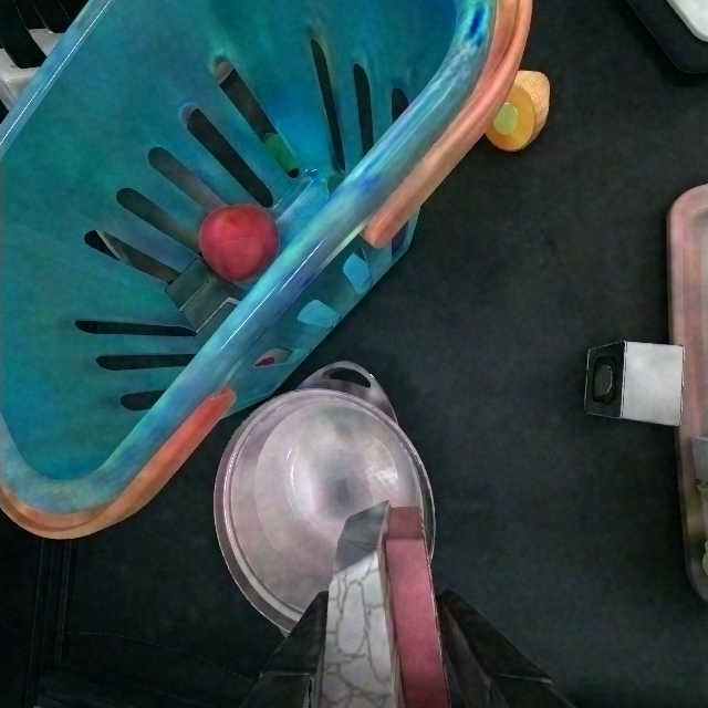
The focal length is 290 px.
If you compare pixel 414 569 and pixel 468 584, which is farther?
pixel 468 584

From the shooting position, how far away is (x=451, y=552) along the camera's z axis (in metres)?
0.18

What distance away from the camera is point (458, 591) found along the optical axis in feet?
0.57

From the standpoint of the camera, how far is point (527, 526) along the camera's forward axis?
16.9cm

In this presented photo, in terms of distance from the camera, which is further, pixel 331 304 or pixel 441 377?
pixel 441 377

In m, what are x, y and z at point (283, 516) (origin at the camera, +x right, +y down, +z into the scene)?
(-0.048, 0.111, 0.198)

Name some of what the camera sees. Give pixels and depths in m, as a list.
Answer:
- teal basket (430,54): 0.107 m
- red tomato toy (247,249): 0.201 m

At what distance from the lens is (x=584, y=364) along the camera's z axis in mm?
171

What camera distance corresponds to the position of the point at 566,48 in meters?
0.20

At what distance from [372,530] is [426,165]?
10.7 centimetres

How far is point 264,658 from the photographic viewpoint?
0.655ft

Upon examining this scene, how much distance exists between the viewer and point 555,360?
17.5cm

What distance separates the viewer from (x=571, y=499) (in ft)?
0.54

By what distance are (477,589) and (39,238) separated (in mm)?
329

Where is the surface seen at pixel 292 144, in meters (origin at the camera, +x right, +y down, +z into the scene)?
(-0.046, -0.159, 0.218)

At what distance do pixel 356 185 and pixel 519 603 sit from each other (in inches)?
8.96

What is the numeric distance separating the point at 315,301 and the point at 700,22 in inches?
10.16
